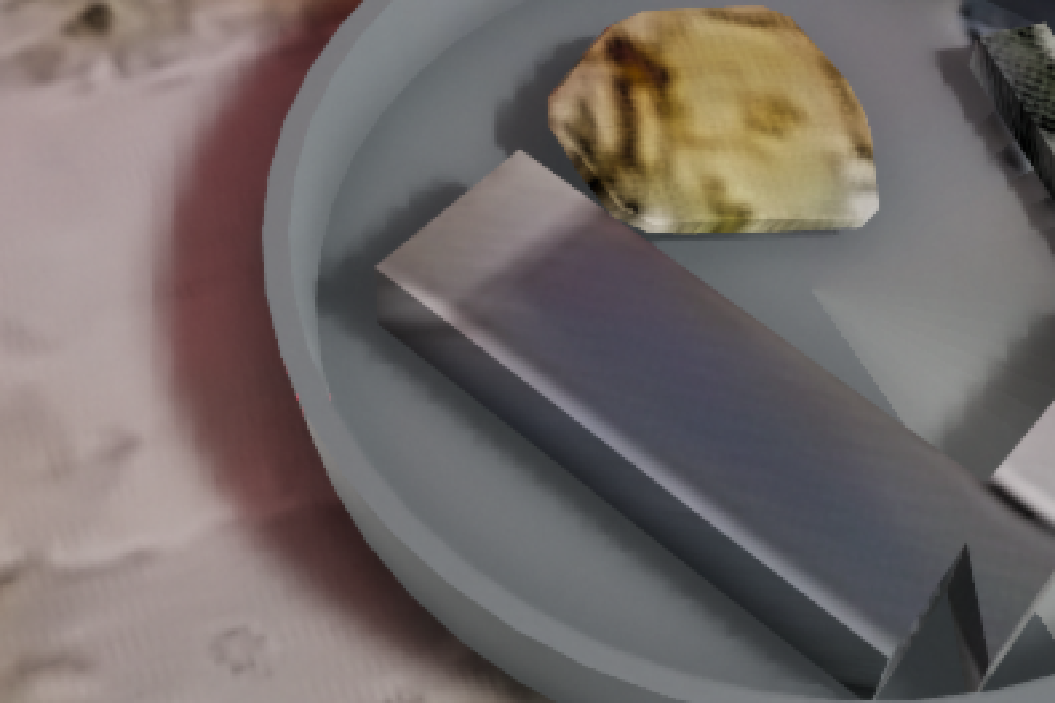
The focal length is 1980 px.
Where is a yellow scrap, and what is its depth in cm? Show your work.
Location: (663, 164)
Opposite edges: (550, 128), (865, 114)
Size in pixels = √((865 - 550)² + (128 - 114)²) = 315 px
Actual size ≈ 5.5 cm
Depth = focal length × actual size / size in pixels = 1980 × 5.5 / 315 = 34.6 cm
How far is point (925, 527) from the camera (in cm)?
28.8
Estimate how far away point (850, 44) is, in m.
0.366
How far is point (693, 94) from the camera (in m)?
0.341
